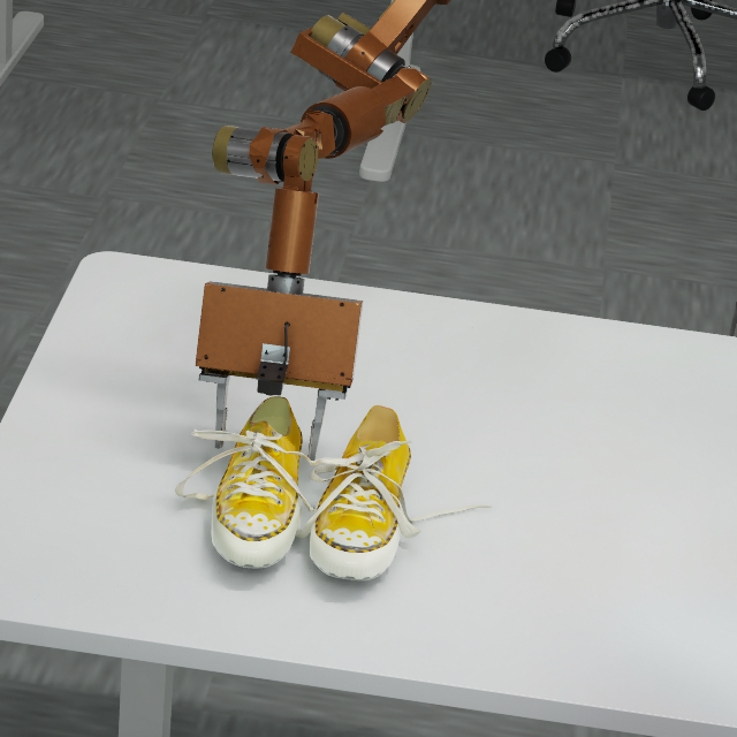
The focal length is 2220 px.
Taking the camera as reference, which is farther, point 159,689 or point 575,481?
point 159,689

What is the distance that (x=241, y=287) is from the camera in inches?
86.18

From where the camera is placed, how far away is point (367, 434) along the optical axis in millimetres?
2259

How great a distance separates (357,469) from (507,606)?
19.6 centimetres

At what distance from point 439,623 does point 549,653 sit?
0.106m

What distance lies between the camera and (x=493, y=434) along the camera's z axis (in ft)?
7.700

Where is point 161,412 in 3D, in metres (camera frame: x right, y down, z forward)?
(-0.216, 0.046, 2.324)

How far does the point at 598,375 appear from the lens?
247.3 cm

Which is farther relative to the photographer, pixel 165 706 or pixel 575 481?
pixel 165 706

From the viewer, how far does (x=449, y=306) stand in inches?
101.49

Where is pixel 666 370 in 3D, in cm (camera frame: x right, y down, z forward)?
(33.5, 0.2, 249.8)

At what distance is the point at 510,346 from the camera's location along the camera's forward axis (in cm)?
251.2

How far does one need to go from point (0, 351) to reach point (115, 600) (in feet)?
6.236

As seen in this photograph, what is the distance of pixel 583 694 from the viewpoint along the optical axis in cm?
198.5

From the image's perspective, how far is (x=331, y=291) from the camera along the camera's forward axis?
2.583 metres

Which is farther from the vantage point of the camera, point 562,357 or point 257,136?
point 562,357

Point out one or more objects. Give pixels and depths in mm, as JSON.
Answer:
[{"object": "yellow sneaker", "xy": [371, 529], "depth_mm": 2093}]

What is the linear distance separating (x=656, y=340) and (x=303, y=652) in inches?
29.00
